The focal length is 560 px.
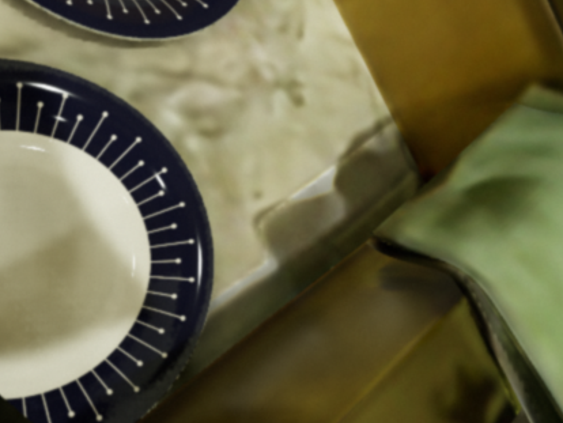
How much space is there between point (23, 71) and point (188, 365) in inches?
5.47

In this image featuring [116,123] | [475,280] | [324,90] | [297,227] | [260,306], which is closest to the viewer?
[475,280]

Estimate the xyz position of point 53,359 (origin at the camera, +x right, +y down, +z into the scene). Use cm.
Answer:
(-8.8, 5.7, 21.9)

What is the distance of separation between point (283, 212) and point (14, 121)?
0.13 metres

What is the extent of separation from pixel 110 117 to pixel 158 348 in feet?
0.32

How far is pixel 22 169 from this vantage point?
0.741 ft

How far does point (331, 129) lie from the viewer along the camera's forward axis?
32.2 cm

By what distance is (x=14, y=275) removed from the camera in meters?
0.22

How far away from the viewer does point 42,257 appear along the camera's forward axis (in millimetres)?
224

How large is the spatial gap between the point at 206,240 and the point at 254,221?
1.65 inches

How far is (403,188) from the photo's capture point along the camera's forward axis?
1.131 ft

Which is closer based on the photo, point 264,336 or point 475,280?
point 475,280

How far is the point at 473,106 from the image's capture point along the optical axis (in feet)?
1.01

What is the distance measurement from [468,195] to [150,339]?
144 millimetres

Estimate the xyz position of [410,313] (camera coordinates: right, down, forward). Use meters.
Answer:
(0.045, 0.036, 0.195)

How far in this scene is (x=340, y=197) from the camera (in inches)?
12.46

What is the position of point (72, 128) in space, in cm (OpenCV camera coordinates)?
(-8.5, -3.4, 23.3)

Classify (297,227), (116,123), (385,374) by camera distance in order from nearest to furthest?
(385,374), (116,123), (297,227)

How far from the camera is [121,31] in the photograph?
0.802ft

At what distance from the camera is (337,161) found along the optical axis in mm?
320

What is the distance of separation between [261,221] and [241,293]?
0.04 m

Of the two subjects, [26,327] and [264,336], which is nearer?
[26,327]

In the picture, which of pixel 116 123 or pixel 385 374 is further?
pixel 116 123
